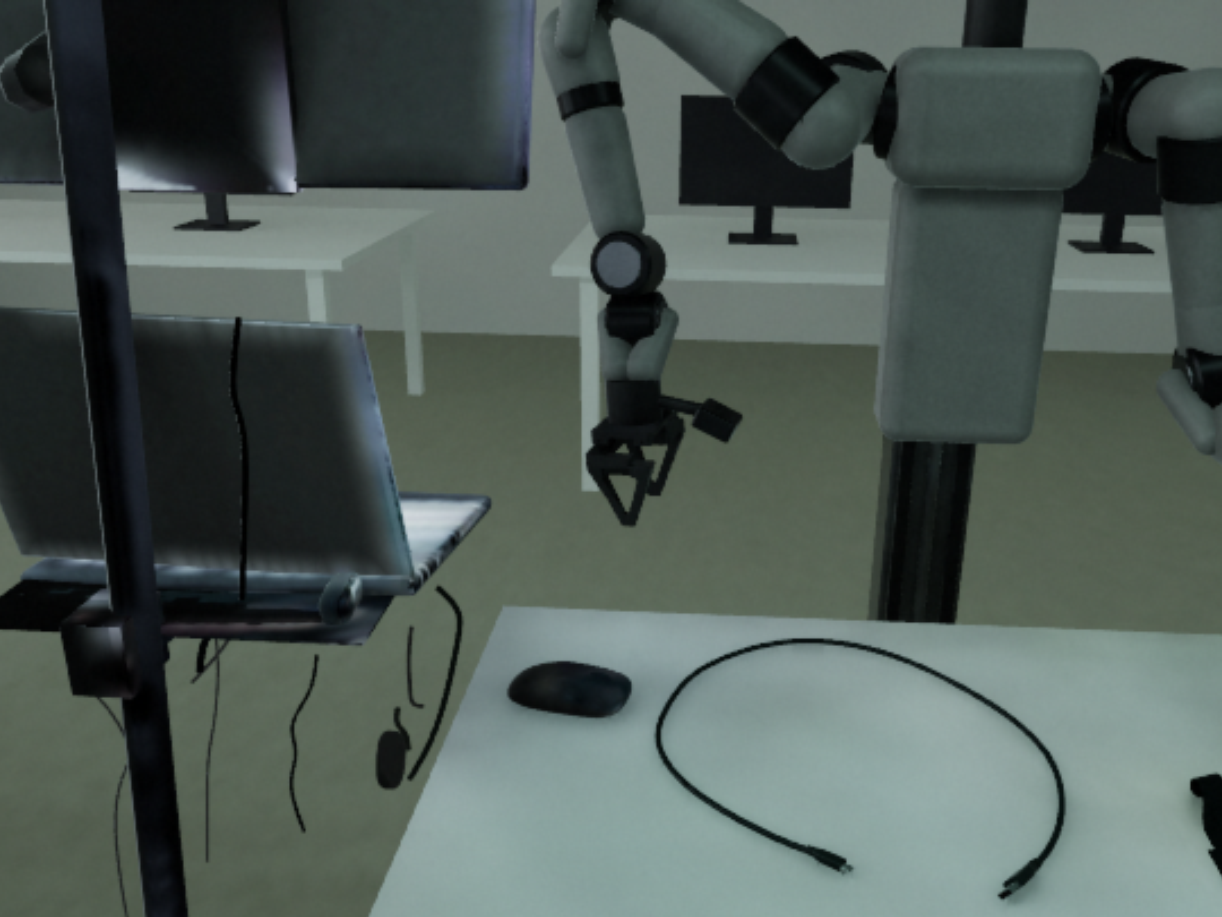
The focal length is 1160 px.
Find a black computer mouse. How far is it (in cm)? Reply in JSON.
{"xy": [600, 691], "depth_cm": 106.1}
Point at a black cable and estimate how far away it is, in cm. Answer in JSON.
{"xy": [831, 861], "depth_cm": 86.9}
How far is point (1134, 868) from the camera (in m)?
0.879
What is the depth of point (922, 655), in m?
1.184
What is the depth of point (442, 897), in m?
0.837
